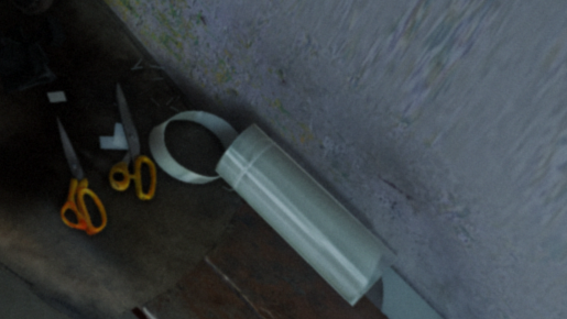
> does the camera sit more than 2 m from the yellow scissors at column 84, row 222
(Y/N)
N.
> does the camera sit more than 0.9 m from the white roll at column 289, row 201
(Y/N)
Y.
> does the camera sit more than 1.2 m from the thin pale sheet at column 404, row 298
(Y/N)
Y.
